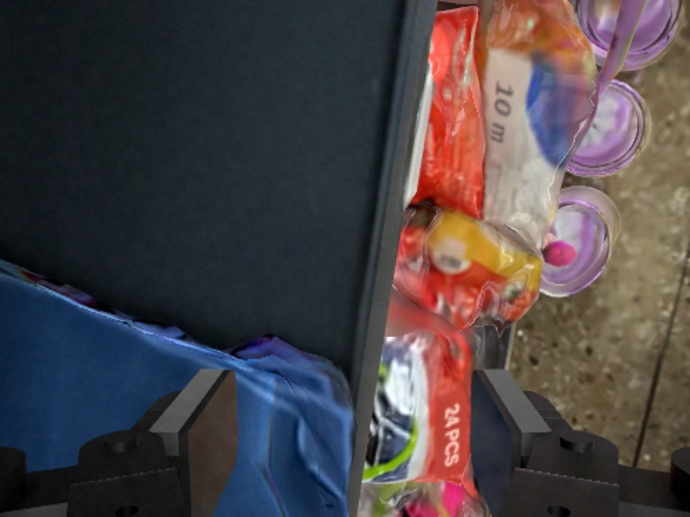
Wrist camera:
Depth ordering question: pixel (252, 18) in front of the plastic pack near (553, 86) relative to the camera? Return JSON.
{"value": true}
Which object has the greater depth, pixel (377, 326) or pixel (523, 146)? Return JSON.
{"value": "pixel (523, 146)"}
I'd like the distance from the camera to pixel (538, 190). Use cm. Return JSON.
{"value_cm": 58.6}
Along the viewing direction, how far away is pixel (17, 343)? Use cm. Return JSON.
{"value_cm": 39.3}
Tell me which of pixel (248, 484) and pixel (549, 49) is more distant from the lens. Return JSON.
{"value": "pixel (549, 49)"}
How distant is the plastic pack near (553, 86) from pixel (549, 49)? Use cm. Return JSON.
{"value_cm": 3.6}
